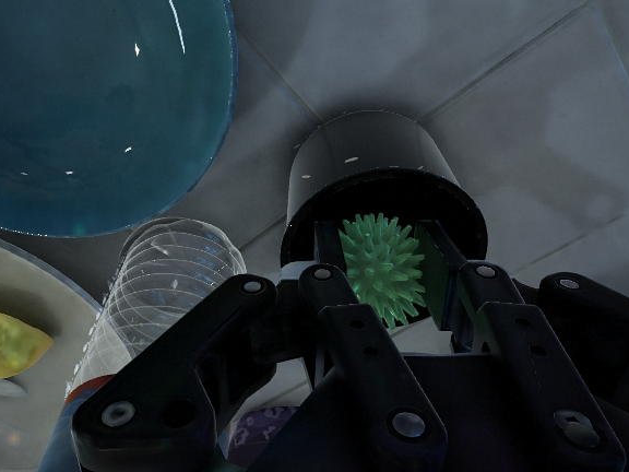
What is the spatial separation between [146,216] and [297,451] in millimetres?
133

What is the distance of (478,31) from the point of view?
195mm

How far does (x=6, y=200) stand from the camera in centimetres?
19.2

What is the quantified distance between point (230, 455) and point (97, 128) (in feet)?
0.748

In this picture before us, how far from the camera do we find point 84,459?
3.10 inches

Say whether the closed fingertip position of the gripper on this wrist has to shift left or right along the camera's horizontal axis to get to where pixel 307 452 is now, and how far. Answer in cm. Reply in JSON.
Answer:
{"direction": "left", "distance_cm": 2.1}

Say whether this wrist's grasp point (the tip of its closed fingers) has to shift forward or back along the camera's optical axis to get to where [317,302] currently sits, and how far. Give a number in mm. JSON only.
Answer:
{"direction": "back", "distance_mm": 61}

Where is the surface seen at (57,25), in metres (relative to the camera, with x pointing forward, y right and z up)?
(0.182, -0.098, 0.080)

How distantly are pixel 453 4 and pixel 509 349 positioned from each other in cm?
14.6

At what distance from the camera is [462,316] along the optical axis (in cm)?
13.4

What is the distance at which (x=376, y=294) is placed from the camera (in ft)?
0.530

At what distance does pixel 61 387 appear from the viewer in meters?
0.306

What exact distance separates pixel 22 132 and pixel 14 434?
0.235 m

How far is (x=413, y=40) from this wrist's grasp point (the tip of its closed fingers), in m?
0.086

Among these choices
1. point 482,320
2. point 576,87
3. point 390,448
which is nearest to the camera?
point 390,448

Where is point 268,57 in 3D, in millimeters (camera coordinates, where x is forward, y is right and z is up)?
(198, -19, 73)

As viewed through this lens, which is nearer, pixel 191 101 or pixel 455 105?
pixel 191 101

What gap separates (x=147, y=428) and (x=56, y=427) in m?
0.105

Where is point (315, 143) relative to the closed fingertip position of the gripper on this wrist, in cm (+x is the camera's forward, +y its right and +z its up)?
(2.8, -2.0, 4.2)

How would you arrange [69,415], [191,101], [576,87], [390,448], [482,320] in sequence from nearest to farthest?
[390,448], [482,320], [69,415], [191,101], [576,87]

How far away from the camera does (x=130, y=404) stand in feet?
0.269

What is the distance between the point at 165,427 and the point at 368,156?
0.120 m

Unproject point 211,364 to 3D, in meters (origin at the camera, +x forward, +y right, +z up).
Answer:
(0.100, -0.021, -0.027)

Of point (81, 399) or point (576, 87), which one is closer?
point (81, 399)

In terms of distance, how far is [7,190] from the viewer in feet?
0.634

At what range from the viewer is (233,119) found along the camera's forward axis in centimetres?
21.3

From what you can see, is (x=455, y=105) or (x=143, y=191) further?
(x=455, y=105)
